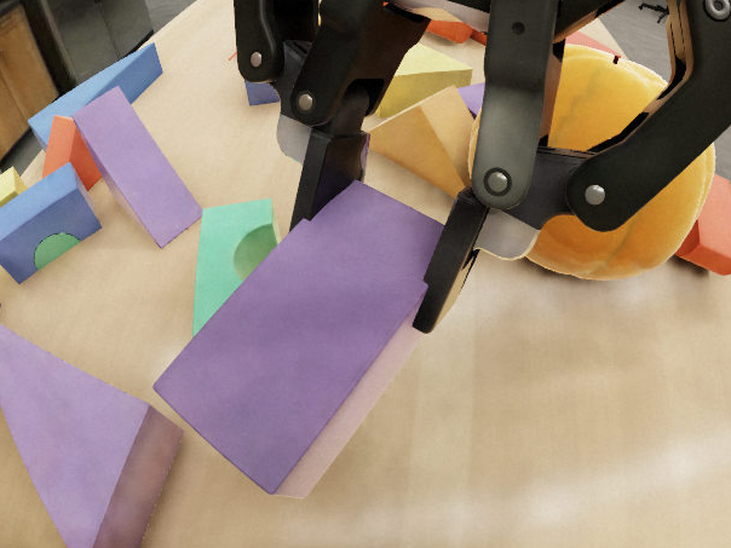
Of the long purple wedge block seen at (93, 474) and the small blue block seen at (34, 223), the one in front from the camera's view is the long purple wedge block.
Checking pixel (540, 214) against pixel (107, 234), the farther from the camera turns out to be pixel (107, 234).
In this image, the depth of pixel (93, 229) is roughly 9.9 inches.
The range from the camera to pixel (304, 197) is 4.3 inches.
Along the optical axis, pixel (508, 283) is offset behind pixel (360, 457) by 2.0 inches.
Measured from the camera, pixel (470, 523) is 6.2 inches away.
